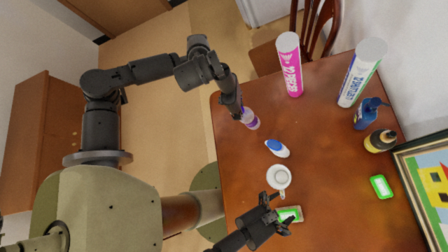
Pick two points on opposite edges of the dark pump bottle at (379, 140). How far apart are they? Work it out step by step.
Actual span ≈ 7.5 cm
Opposite edges: (374, 130), (384, 151)
Span in pixels = √((384 − 374)² + (151 − 130)²) = 23 px
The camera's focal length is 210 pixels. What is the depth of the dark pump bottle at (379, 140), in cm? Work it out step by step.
Distance = focal length × actual span ÷ span in pixels = 210 × 7.5 ÷ 23 = 68.5 cm
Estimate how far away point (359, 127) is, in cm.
82.1
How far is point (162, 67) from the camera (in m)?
0.634
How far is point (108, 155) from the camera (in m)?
0.520
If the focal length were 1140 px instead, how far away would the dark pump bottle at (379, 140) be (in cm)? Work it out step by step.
Distance = focal length × actual span ÷ span in pixels = 1140 × 7.5 ÷ 23 = 371.7 cm
